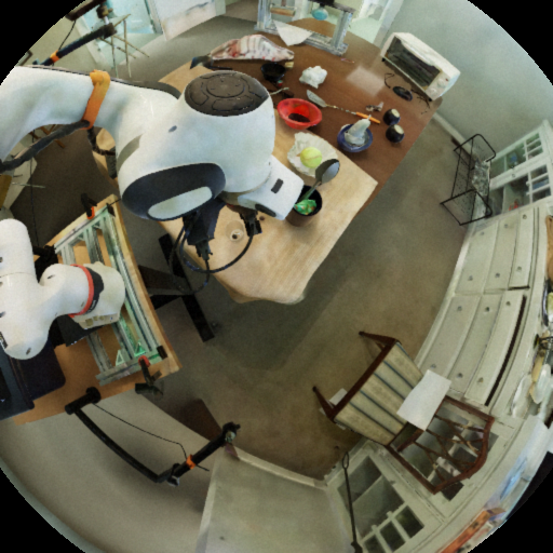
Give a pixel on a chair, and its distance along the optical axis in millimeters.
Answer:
[358, 413], 913 millimeters

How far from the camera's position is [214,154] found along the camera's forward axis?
0.178 m

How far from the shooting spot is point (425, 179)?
5.137 ft

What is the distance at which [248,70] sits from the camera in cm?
66.3

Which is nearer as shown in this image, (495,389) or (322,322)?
(495,389)

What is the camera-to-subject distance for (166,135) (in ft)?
0.502

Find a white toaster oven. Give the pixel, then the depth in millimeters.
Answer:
(404, 51), 595 millimeters

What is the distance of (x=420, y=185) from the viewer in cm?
155.4

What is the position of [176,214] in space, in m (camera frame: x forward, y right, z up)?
(0.228, -0.108, 0.067)

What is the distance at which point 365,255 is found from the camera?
4.766ft

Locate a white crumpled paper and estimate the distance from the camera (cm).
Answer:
[317, 78], 65.3 cm

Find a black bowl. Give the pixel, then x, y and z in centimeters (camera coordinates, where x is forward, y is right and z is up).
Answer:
(267, 68), at (64.4, -3.6, 80.8)

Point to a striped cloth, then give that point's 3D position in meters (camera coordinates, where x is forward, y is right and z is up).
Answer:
(257, 46), at (0.591, -0.075, 0.906)

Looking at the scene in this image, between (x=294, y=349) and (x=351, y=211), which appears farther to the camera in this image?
(x=294, y=349)

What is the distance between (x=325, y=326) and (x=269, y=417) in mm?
702

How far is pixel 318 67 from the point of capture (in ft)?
2.179

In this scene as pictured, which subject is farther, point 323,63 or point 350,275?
point 350,275

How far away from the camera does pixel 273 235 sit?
60.6 cm

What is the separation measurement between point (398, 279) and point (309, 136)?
1.215 m

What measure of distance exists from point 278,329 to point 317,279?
0.390 meters

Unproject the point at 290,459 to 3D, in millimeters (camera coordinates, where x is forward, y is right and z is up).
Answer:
(1292, 96, -1306)

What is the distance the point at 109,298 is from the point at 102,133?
643 millimetres
